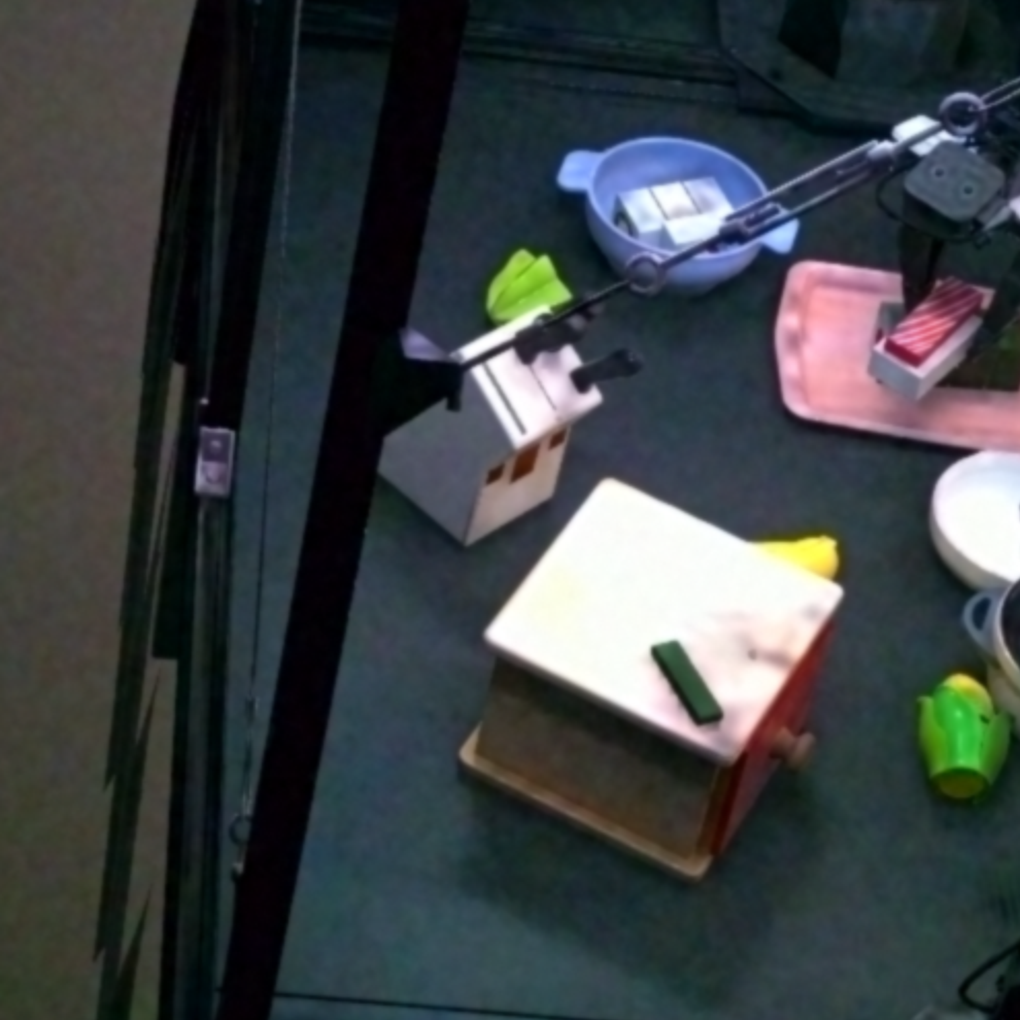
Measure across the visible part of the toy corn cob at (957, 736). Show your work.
True span ≈ 5.3 cm
Opposite edges: (933, 791), (972, 704)
Apparent span = √((972 − 933)² + (791 − 704)²) = 95 px
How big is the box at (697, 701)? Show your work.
True span ≈ 18.6 cm
Opposite edges: (505, 605), (809, 758)
Apparent span = √((809 − 505)² + (758 − 605)²) = 340 px
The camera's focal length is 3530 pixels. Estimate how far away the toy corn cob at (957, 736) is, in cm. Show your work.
Distance = focal length × true span / apparent span = 3530 × 5.3 / 95 = 196.9 cm
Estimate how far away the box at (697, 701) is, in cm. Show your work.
Distance = focal length × true span / apparent span = 3530 × 18.6 / 340 = 193.1 cm
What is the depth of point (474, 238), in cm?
226.2
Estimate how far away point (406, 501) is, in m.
2.082
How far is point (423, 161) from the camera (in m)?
1.156
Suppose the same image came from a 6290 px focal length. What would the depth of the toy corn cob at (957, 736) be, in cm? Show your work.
Distance = focal length × true span / apparent span = 6290 × 5.3 / 95 = 350.9 cm
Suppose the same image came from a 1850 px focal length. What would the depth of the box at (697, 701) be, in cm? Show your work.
Distance = focal length × true span / apparent span = 1850 × 18.6 / 340 = 101.2 cm
